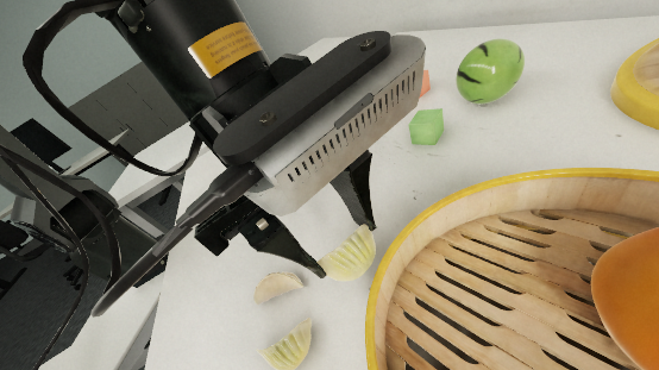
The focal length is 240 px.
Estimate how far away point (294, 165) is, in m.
0.07
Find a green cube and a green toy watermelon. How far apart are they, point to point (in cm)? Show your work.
Green cube: at (422, 133), depth ≈ 32.6 cm
Green toy watermelon: at (482, 81), depth ≈ 30.2 cm
Offset across the image ≈ 8.8 cm
Depth offset = 32.6 − 30.2 = 2.4 cm
Total distance = √(offset across the image² + depth offset²) = √(8.8² + 2.4²) = 9.1 cm
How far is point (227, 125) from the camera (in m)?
0.09
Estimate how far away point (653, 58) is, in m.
0.24
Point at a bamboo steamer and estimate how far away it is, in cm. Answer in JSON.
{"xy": [412, 261], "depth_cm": 20.2}
